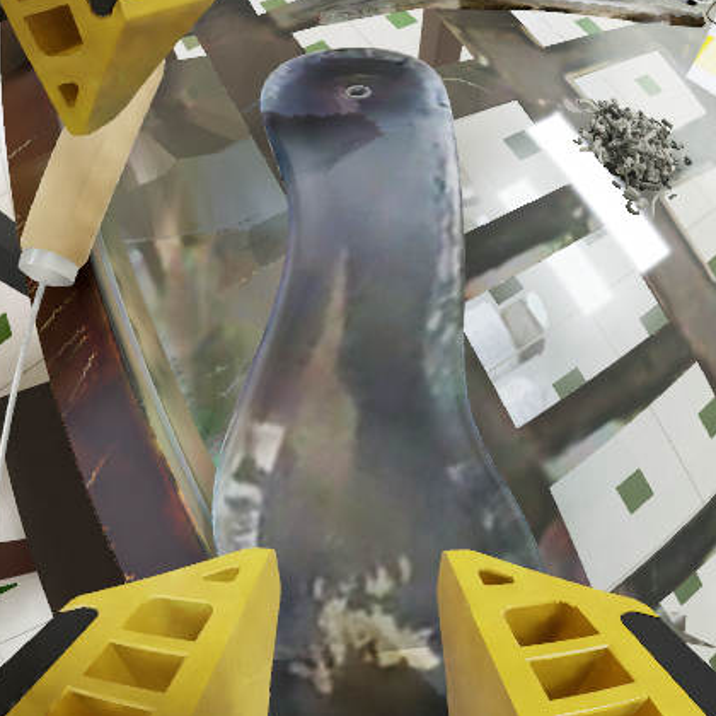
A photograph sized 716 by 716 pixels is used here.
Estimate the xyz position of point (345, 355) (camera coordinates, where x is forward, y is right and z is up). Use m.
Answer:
(0.119, -0.003, 0.001)

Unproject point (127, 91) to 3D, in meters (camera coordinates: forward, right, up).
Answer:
(0.087, -0.048, 0.055)

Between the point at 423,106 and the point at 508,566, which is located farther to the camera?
the point at 423,106

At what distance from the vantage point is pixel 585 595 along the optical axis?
0.064 metres

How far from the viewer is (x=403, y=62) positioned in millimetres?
140

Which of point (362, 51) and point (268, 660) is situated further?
point (362, 51)

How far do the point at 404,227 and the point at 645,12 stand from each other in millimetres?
148

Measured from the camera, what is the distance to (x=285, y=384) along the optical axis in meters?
0.118

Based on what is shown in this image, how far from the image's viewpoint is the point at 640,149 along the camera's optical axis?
5.16 inches

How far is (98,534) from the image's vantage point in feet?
1.013

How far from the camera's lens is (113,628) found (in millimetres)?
56

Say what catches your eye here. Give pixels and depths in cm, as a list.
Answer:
- awl (70,203): 11.7 cm

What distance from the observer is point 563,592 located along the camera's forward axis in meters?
0.066

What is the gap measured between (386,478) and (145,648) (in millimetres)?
73

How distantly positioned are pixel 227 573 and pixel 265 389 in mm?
49

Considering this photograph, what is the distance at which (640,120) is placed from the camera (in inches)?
5.28

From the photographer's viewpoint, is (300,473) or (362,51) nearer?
(300,473)

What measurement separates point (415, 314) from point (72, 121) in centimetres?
8.7
